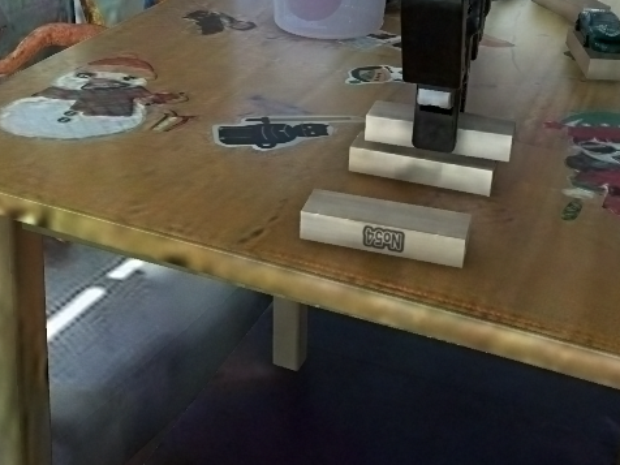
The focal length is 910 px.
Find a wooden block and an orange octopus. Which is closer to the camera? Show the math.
Wooden block: at (327, 219), depth ≈ 41.8 cm
Orange octopus: at (55, 35), depth ≈ 154.1 cm
Depths: 41.8 < 154.1
Closer: wooden block
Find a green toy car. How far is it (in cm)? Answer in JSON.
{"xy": [611, 31], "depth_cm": 61.9}
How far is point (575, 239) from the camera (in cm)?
42.7
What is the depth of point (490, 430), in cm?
106.1
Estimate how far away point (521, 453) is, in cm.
102.7
